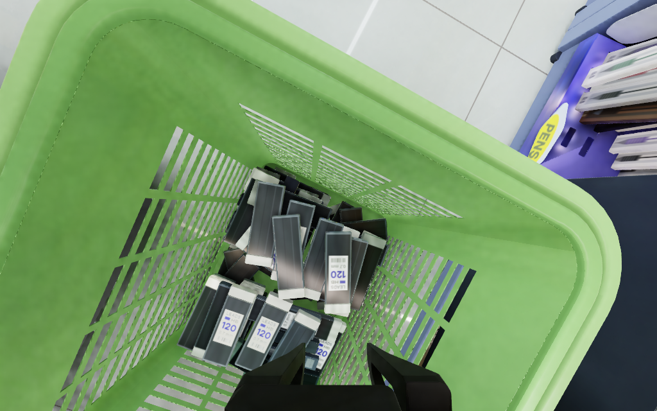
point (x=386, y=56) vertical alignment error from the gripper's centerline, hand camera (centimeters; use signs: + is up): 35.2
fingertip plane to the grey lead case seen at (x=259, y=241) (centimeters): 6.9
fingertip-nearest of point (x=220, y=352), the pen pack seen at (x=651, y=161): point (x=220, y=352)
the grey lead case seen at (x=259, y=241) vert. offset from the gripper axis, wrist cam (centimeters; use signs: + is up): 8.1
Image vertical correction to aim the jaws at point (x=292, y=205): up
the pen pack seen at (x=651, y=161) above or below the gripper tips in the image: above
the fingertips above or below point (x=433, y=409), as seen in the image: above
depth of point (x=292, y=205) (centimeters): 23.0
